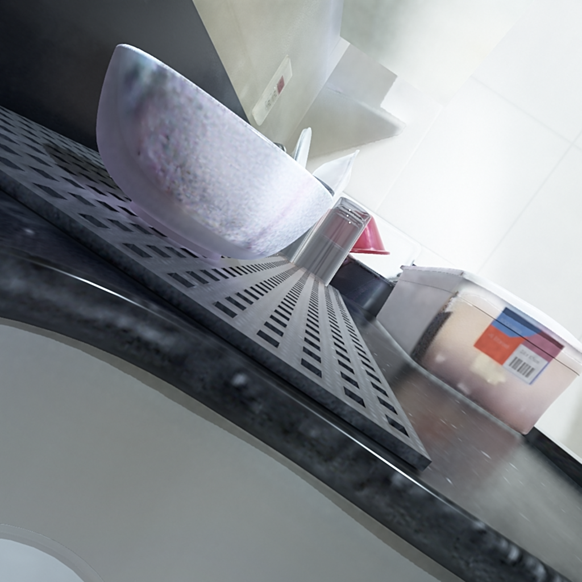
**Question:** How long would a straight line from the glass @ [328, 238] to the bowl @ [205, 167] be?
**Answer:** 42 cm

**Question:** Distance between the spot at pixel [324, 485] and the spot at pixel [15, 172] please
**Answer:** 14 cm

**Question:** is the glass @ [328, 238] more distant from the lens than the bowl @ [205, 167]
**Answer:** yes

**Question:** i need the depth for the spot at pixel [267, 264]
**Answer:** 38 cm

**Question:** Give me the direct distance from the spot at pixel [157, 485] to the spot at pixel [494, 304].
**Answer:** 36 cm

